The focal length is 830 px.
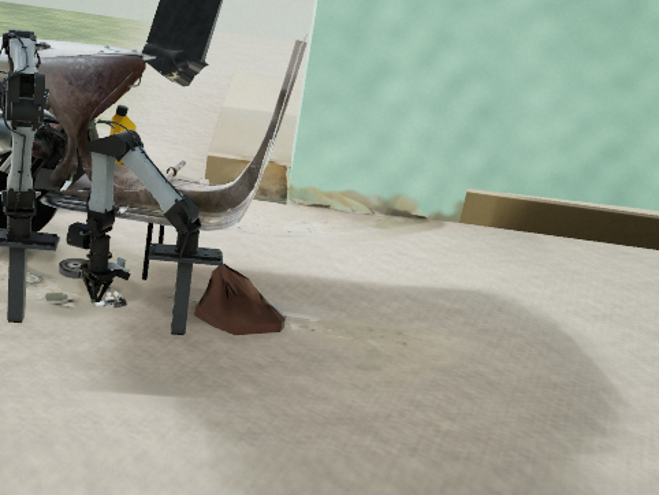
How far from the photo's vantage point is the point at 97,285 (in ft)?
8.083

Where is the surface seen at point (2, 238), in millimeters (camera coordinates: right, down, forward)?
(-890, -24, 2243)

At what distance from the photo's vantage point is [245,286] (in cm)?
255.5

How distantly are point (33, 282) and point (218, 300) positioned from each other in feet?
1.964

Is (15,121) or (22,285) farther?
(22,285)

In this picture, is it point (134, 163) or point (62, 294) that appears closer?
point (134, 163)

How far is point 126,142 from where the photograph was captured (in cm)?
229.8

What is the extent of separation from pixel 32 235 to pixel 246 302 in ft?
2.149

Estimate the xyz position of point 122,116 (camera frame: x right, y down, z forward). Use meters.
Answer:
(-0.711, -0.447, 2.844)

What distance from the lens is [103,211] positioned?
239.4cm

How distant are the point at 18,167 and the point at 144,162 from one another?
13.10 inches

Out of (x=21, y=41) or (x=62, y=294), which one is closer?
(x=21, y=41)

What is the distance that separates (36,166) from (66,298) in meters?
0.421

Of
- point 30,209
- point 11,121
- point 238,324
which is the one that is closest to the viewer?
point 11,121

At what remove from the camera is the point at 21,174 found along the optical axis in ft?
7.181

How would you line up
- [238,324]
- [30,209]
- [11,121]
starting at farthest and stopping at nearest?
1. [238,324]
2. [30,209]
3. [11,121]

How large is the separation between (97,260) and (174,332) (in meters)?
0.312

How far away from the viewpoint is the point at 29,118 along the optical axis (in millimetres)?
2112

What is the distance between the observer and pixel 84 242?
245.4cm

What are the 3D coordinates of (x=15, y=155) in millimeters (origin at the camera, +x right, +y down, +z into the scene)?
(-821, -241, 2162)

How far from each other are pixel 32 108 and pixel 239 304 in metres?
0.830

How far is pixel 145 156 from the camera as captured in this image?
233.1 centimetres

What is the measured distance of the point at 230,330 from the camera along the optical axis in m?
2.504
